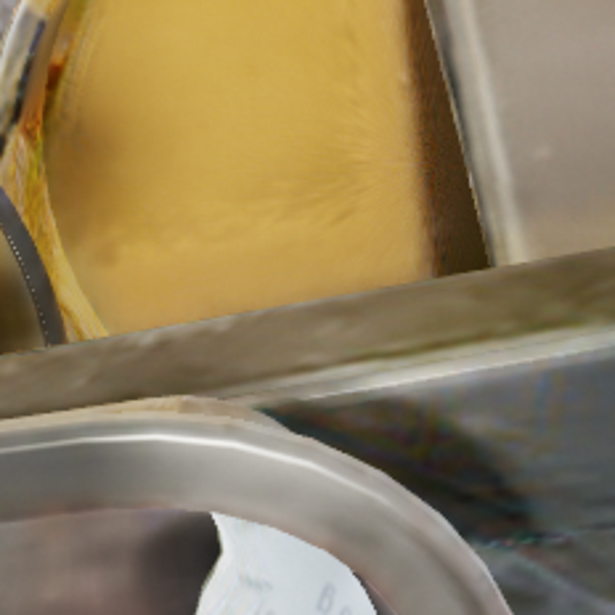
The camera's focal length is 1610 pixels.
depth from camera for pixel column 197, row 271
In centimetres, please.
55.3 centimetres
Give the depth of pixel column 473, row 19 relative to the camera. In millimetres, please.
358 millimetres
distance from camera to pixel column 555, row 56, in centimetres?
34.9 centimetres
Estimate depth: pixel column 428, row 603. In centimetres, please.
16.9 centimetres
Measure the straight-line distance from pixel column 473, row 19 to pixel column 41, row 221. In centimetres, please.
22.1 centimetres
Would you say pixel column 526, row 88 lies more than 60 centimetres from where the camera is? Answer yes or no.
No
